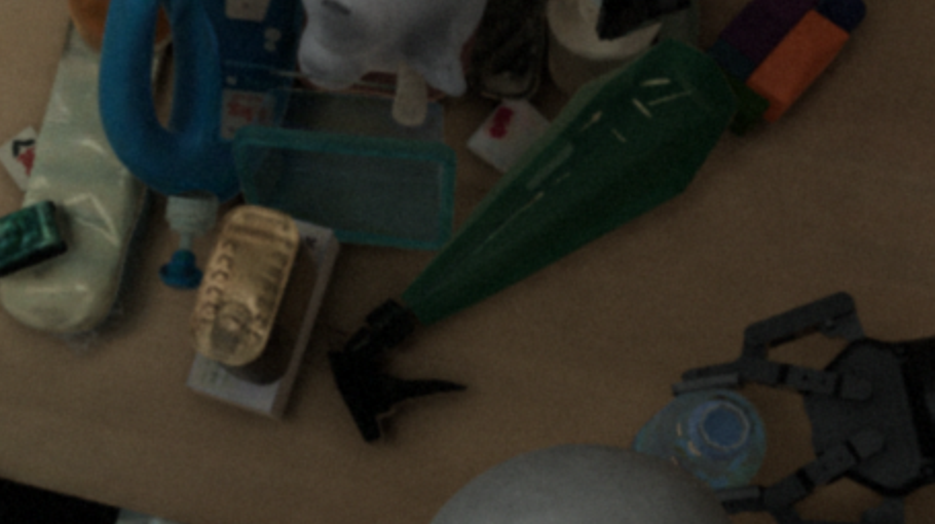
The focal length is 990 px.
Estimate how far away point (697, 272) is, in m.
0.675
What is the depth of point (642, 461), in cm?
29.0
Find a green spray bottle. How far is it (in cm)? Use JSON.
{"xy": [652, 157], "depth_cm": 62.0}
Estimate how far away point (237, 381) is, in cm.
64.8
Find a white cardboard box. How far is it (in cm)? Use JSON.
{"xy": [212, 383], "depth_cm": 64.9}
